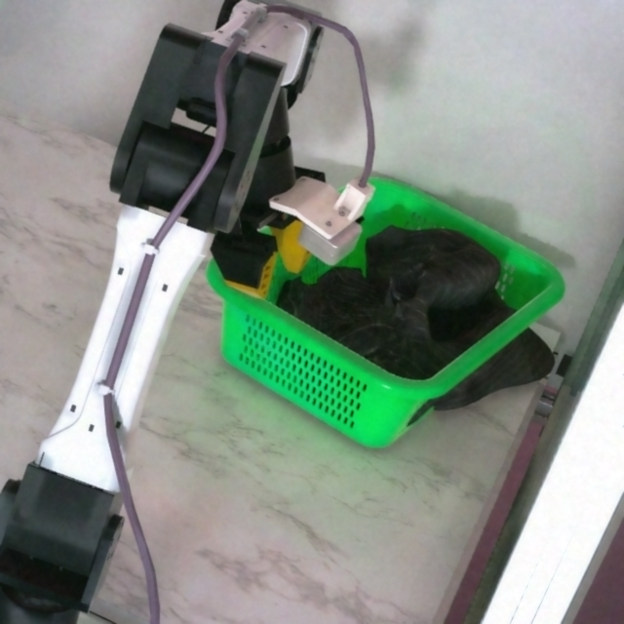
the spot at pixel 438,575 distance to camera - 139 centimetres
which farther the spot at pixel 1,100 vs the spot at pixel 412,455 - The spot at pixel 1,100
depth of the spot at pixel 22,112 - 191 centimetres
